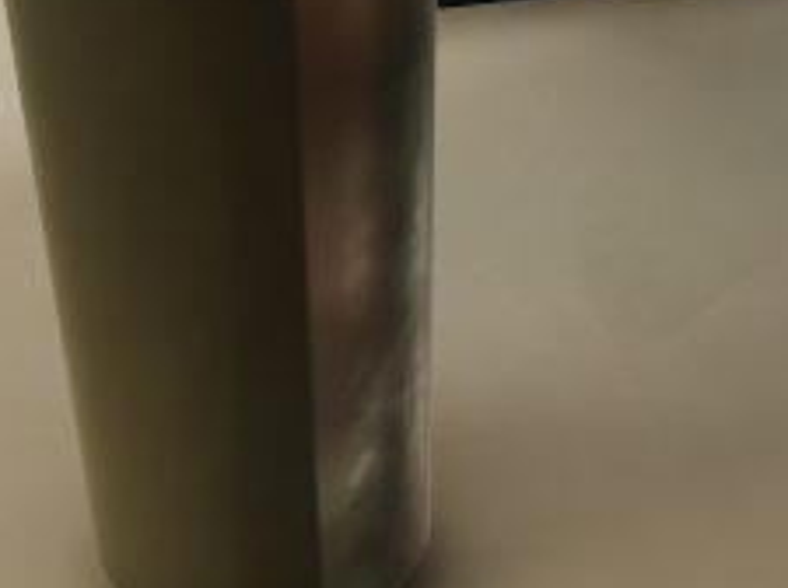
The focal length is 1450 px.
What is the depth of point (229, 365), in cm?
25.0
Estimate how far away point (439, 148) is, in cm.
46.2
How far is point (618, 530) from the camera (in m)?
0.311
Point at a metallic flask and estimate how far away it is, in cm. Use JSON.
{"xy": [208, 344], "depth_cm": 24.8}
